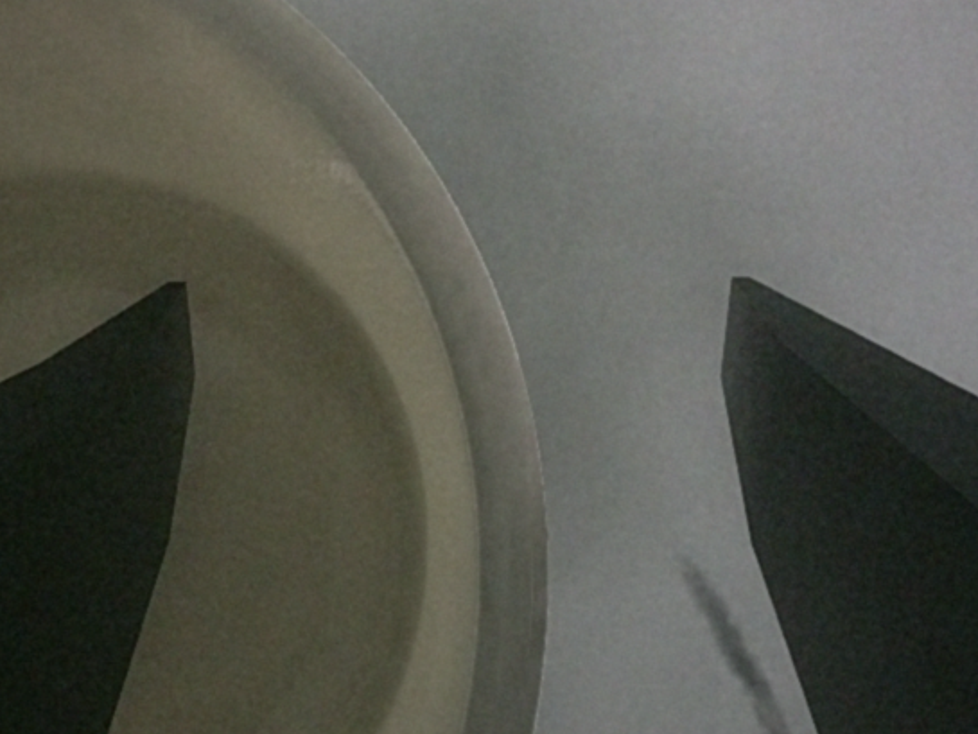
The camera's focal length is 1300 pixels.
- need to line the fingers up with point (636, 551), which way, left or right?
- right
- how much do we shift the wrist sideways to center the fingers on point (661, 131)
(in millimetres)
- right: 28 millimetres
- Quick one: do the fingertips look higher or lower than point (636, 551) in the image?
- higher
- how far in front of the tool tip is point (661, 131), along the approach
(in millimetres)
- about 69 millimetres
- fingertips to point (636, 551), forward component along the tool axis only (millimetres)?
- about 33 millimetres
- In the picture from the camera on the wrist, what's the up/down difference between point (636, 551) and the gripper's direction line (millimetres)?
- down: 50 millimetres
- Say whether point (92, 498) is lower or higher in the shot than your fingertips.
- lower
